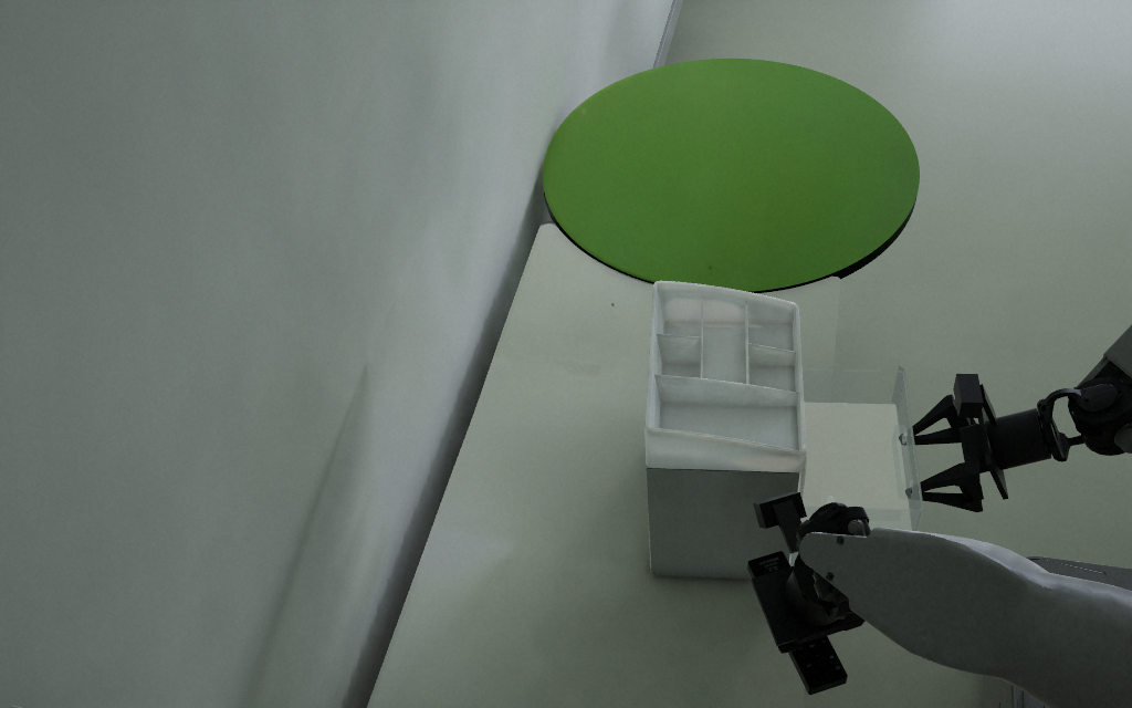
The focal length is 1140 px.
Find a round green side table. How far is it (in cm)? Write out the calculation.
Location: (722, 163)
Edge pixels: (545, 157), (917, 190)
Span in pixels = √((917 - 545)² + (190 - 157)²) = 373 px
True span ≈ 59.4 cm
Distance from the camera = focal length × true span / span in pixels = 1140 × 59.4 / 373 = 181.5 cm
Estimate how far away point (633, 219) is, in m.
1.765
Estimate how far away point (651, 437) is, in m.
1.146
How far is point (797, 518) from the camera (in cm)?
108.3
